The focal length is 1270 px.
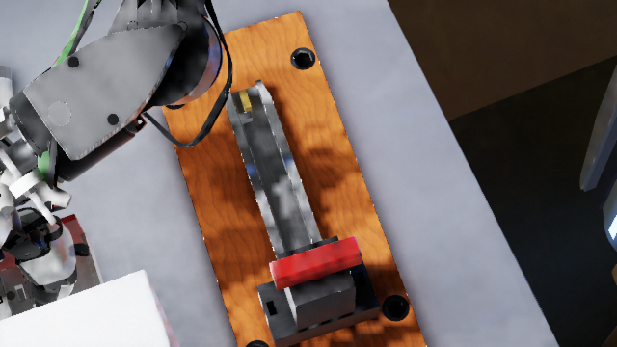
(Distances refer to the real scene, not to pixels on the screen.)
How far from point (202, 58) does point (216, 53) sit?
0.109 ft

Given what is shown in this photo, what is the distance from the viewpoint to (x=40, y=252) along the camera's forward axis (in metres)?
0.76

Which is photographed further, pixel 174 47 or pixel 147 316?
pixel 174 47

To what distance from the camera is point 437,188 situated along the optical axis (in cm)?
91.6

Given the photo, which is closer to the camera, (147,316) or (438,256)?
(147,316)

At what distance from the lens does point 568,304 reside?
55.56 inches

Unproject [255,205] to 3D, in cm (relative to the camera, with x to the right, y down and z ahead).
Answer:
(-3.7, 2.3, 90.5)

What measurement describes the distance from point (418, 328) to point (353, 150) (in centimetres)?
14.3

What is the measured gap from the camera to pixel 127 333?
2.046 ft

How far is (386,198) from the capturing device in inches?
35.98

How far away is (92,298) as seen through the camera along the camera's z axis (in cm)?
63.1

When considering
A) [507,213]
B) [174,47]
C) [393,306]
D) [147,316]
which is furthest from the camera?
[507,213]

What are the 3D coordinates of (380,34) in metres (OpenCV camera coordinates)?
(0.055, -0.106, 0.965)

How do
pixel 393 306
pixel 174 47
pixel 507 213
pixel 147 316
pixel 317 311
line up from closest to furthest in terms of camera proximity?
pixel 147 316
pixel 174 47
pixel 317 311
pixel 393 306
pixel 507 213

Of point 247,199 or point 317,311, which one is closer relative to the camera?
point 317,311

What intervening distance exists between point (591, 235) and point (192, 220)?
2.184 feet

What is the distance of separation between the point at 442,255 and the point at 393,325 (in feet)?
0.21

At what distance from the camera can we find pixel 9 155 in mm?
714

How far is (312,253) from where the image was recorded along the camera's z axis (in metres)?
0.78

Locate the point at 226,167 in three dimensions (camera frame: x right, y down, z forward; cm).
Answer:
(-6.0, -0.5, 91.7)

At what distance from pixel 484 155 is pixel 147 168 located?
2.101 ft

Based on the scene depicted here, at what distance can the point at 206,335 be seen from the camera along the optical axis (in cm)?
87.8

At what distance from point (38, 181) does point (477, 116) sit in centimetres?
89.4
